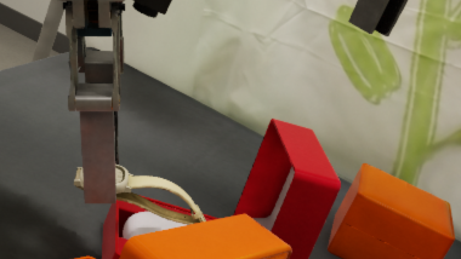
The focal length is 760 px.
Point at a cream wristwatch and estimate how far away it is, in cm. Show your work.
Position in the image: (121, 185)
Edge pixels: (152, 212), (166, 179)
Size in pixels = sqrt((166 - 152)^2 + (212 - 179)^2) = 36 px
Physical size ≈ 2.7 cm
Depth = focal length * physical size / size in pixels = 760 * 2.7 / 36 = 57.0 cm
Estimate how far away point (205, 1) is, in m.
0.954
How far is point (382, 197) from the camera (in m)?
0.744
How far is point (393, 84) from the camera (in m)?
0.896
